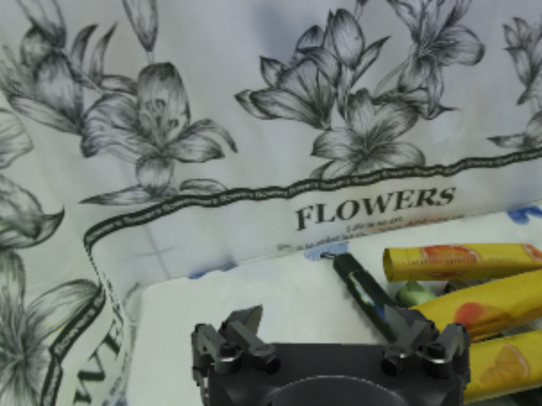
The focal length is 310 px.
If I'm looking through this camera, how far away is the spot at (460, 317)?
0.331 m
distance from the yellow umbrella sleeve at (419, 267) to the spot at (142, 337)?
0.401 m
Is the spot at (238, 380) nearer the camera than the spot at (179, 369), or is it the reverse?
the spot at (238, 380)
What's the distance to the yellow umbrella sleeve at (419, 267) from the camera position?
0.394 m
Which of the spot at (444, 337) and the spot at (142, 337) is the camera farther from?
the spot at (142, 337)
